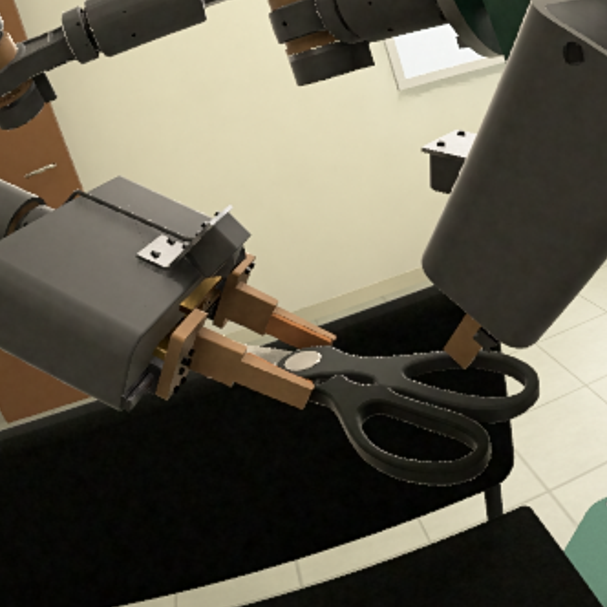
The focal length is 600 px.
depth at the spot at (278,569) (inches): 54.3
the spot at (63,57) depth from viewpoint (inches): 22.4
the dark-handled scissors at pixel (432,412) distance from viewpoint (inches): 9.4
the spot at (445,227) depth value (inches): 6.5
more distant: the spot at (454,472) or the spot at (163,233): spot at (163,233)
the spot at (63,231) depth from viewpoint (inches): 11.0
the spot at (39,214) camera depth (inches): 11.6
